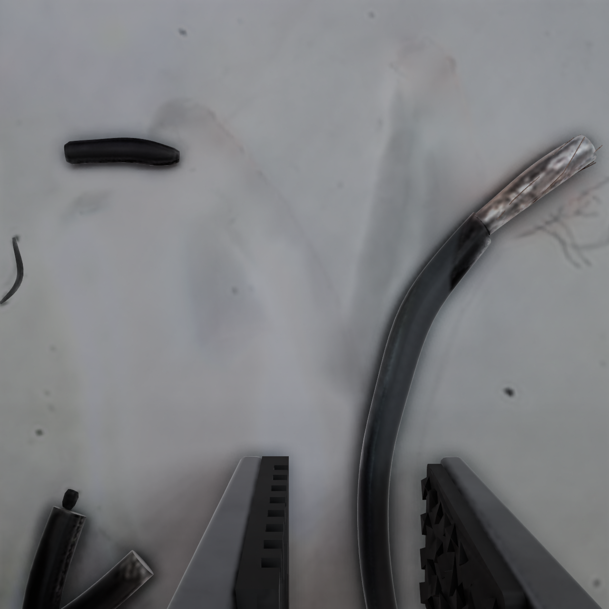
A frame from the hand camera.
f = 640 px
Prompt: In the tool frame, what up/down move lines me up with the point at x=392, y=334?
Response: Move the gripper 2.9 cm up.

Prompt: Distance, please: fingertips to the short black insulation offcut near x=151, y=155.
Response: 6.7 cm in a straight line.

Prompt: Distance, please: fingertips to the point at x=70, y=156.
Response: 7.4 cm in a straight line.

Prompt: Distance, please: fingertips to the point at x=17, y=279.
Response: 6.8 cm in a straight line.

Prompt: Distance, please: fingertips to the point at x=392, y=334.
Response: 3.1 cm in a straight line.

